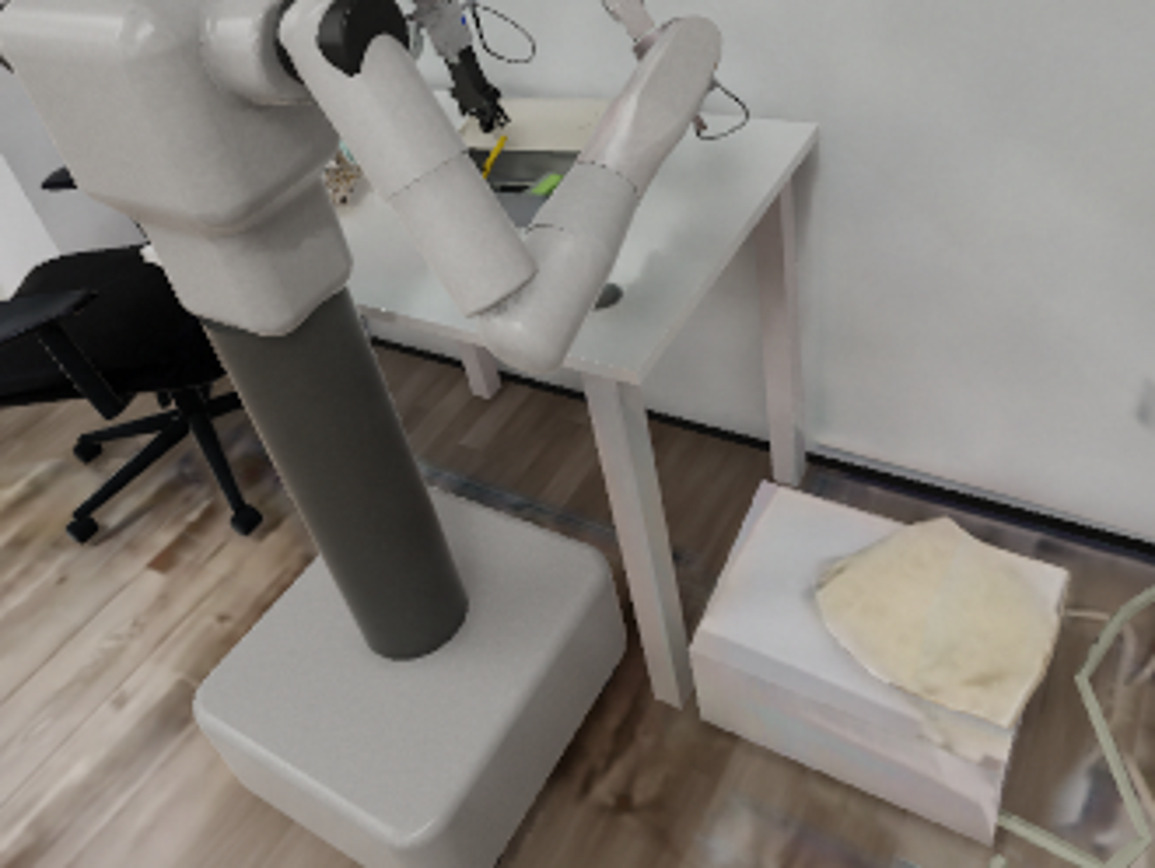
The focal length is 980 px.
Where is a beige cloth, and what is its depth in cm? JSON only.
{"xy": [925, 579], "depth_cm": 142.2}
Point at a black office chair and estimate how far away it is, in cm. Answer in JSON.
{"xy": [89, 348], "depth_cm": 195.1}
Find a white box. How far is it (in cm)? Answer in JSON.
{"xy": [939, 768], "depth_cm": 129.2}
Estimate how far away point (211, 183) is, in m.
0.91
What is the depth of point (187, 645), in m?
1.87
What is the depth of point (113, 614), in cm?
197.1
